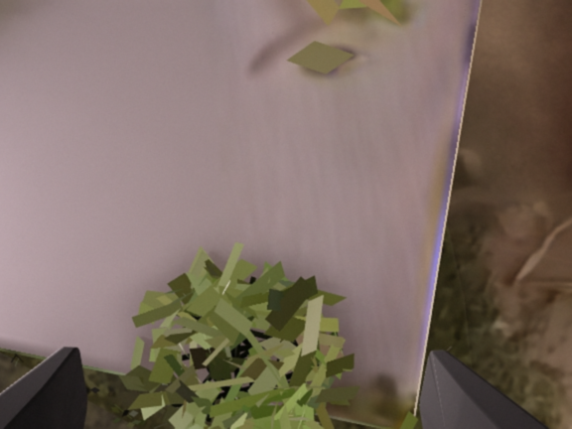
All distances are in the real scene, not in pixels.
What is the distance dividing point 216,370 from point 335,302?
0.031m

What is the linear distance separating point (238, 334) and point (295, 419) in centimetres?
2.2

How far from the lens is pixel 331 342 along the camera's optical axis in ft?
0.451

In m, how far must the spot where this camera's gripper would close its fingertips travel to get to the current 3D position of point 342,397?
0.027

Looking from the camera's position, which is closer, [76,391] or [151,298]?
[76,391]

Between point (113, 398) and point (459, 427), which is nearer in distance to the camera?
point (459, 427)

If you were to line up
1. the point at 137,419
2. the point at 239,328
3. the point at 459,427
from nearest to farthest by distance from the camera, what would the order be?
the point at 459,427
the point at 239,328
the point at 137,419

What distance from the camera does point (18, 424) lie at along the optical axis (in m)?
0.079

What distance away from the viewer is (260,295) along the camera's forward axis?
12.9 cm

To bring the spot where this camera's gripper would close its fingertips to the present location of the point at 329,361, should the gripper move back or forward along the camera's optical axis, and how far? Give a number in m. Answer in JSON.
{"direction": "forward", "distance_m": 0.024}

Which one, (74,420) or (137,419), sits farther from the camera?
(137,419)

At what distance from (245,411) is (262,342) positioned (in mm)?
15

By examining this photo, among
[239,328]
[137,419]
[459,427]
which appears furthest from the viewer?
[137,419]

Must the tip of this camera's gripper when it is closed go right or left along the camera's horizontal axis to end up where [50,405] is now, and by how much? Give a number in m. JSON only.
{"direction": "left", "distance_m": 0.029}

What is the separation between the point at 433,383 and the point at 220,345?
0.156ft

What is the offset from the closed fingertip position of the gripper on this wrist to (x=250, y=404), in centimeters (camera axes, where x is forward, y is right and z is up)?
(2.1, -0.2, -1.2)

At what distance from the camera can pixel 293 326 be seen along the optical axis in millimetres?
132

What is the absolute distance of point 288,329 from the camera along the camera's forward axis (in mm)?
131

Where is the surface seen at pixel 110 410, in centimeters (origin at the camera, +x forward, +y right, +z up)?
(87.1, -25.2, -28.2)

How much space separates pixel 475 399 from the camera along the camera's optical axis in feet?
0.289

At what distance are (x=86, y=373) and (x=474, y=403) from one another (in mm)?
872

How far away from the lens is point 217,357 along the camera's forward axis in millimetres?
136

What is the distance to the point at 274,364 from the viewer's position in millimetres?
135

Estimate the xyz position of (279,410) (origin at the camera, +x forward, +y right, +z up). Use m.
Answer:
(0.134, -0.001, -0.043)

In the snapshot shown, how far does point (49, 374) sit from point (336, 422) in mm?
838

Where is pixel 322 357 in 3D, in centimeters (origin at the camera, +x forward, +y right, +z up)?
(13.6, 0.8, -3.2)

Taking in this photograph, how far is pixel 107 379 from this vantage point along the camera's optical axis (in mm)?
876
